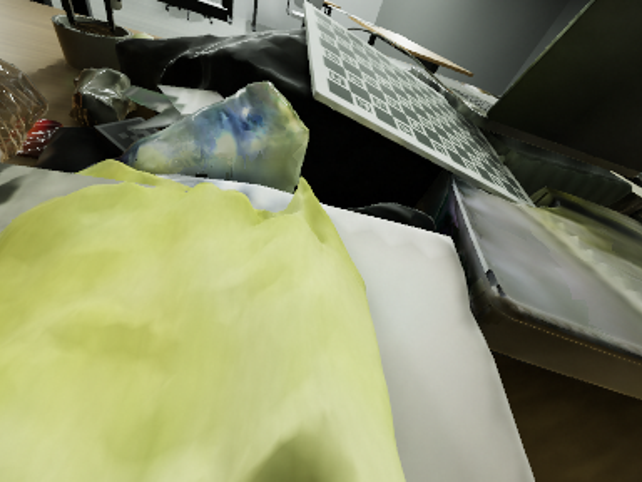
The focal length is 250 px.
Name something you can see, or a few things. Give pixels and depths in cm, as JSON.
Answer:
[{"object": "white patterned board", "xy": [343, 64], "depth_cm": 22.6}]

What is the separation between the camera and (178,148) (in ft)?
0.562

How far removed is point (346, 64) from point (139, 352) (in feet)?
0.851

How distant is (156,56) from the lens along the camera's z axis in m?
0.294

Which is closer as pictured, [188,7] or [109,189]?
[109,189]

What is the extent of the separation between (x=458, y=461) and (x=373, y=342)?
7.3 centimetres

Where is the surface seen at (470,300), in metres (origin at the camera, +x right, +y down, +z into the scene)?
(0.092, 0.036, 0.157)

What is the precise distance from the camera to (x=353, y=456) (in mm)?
67

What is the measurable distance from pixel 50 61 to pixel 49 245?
415 mm

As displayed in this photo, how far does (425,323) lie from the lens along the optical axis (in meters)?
0.140

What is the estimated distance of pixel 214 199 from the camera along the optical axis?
0.139m

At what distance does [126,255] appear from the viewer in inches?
4.51

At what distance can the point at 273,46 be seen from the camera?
23.2 cm

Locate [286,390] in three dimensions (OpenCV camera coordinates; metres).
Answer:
(-0.010, 0.045, 0.077)

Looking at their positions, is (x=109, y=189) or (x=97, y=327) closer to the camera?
(x=97, y=327)

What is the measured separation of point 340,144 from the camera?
8.92 inches

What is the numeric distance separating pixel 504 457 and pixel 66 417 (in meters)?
0.173

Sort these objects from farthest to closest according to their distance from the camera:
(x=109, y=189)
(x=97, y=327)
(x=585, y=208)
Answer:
(x=585, y=208)
(x=109, y=189)
(x=97, y=327)
